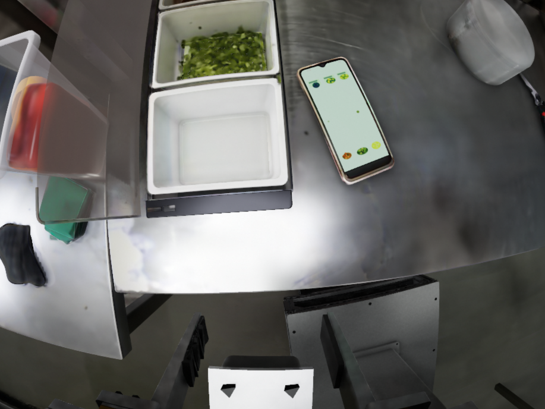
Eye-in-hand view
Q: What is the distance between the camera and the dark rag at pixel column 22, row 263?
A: 363mm.
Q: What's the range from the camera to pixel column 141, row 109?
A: 344mm.
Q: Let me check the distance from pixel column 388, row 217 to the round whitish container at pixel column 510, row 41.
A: 350mm.
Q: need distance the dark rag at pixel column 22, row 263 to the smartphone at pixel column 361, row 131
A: 602mm.
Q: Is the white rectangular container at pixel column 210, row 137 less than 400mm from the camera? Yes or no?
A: Yes.
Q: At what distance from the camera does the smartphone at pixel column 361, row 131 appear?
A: 339mm.
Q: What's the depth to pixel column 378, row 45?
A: 352mm.
